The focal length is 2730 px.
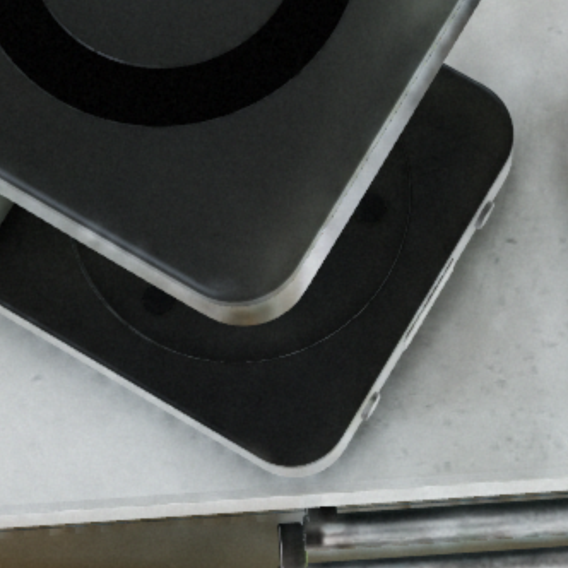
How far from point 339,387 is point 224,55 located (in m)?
0.305

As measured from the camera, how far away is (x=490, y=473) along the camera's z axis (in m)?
1.099

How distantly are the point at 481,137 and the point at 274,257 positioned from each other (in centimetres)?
32.9

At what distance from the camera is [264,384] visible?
1.069 m

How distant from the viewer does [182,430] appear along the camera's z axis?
110.9 cm

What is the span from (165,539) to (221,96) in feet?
2.001

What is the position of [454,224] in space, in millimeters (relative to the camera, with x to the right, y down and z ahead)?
(67, -23, 1078)

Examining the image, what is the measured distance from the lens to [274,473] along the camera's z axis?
1.091m

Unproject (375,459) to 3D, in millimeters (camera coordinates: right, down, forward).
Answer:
(37, 70, 1102)

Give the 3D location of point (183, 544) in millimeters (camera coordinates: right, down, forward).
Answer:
(-51, 132, 1386)

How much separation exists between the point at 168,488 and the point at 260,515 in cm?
19.9

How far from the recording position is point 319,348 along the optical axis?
1.071 m

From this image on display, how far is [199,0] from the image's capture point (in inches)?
31.01

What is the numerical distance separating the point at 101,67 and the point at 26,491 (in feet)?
1.173

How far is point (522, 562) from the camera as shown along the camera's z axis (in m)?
1.317

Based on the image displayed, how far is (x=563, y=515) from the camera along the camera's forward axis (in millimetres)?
1166

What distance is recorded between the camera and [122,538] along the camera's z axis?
1.347 metres
